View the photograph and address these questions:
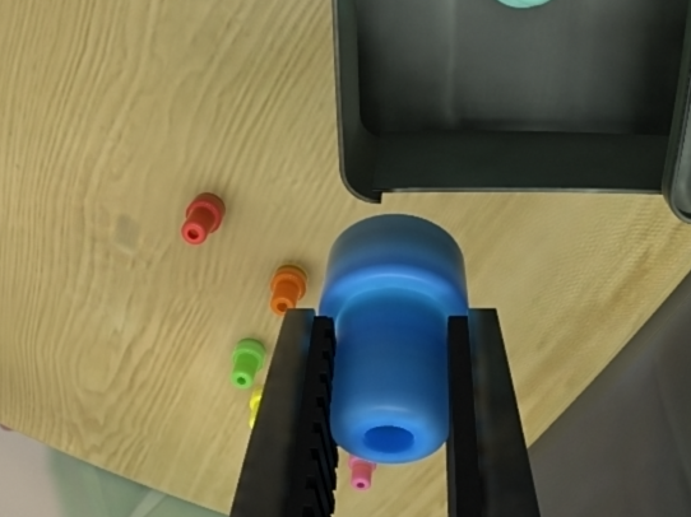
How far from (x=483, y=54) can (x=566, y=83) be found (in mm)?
35

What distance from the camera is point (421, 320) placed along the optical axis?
0.095 metres

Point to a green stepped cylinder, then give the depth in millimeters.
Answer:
(244, 366), 477 millimeters

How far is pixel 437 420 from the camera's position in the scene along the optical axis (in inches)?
3.39

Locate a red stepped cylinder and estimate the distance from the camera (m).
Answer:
(210, 205), 0.424 m

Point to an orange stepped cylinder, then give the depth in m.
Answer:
[282, 282], 0.445 m

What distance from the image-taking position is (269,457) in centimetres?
7.7

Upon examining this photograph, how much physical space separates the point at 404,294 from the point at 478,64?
0.511 ft

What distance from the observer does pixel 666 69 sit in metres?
0.216

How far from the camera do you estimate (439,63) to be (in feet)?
0.746

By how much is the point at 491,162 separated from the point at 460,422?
148 millimetres

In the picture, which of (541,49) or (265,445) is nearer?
(265,445)

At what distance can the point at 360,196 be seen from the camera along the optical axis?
0.650 feet

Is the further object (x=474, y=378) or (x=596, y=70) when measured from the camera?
(x=596, y=70)

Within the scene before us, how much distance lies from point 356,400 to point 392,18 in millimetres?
174

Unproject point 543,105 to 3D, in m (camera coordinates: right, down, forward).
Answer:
(0.076, -0.061, 0.231)

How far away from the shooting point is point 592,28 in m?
0.212

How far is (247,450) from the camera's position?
78mm

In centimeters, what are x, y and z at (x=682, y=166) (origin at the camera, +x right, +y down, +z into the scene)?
(10.4, -3.0, 17.3)

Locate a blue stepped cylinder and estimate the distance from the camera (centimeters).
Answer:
[390, 271], 9.8 centimeters
